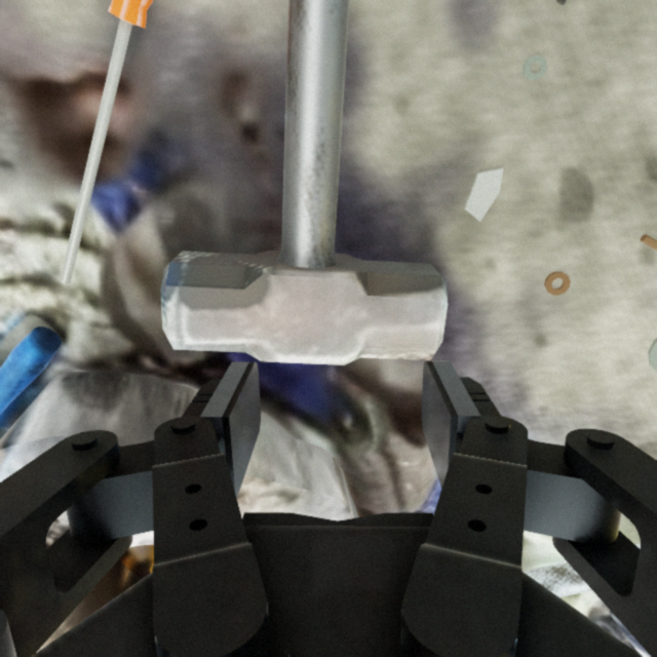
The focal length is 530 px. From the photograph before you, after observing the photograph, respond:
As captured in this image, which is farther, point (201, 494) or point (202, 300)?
point (202, 300)

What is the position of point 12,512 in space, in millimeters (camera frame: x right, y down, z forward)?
(-51, 30, 86)

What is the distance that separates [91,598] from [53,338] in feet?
0.501

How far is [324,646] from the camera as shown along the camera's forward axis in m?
0.062

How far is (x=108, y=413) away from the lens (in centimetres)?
23.4

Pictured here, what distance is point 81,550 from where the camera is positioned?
0.105 meters

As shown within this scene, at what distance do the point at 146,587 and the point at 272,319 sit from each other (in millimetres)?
143

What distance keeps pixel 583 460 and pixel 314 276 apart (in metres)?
0.126

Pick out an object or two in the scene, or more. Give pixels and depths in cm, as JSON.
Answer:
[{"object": "sledgehammer", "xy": [277, 295], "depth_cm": 20.6}, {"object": "blue handled screwdriver", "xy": [40, 348], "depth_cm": 24.9}]

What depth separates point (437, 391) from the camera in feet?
0.433

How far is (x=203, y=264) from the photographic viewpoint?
0.210m

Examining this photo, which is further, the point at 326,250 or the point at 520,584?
the point at 326,250

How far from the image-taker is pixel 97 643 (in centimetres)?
6.3

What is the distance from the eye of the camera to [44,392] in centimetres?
25.8

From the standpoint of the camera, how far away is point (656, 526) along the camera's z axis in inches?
3.25

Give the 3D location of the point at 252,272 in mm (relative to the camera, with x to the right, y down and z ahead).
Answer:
(-30, -22, 207)

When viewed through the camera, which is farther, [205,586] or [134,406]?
[134,406]

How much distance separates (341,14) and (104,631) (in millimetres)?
192
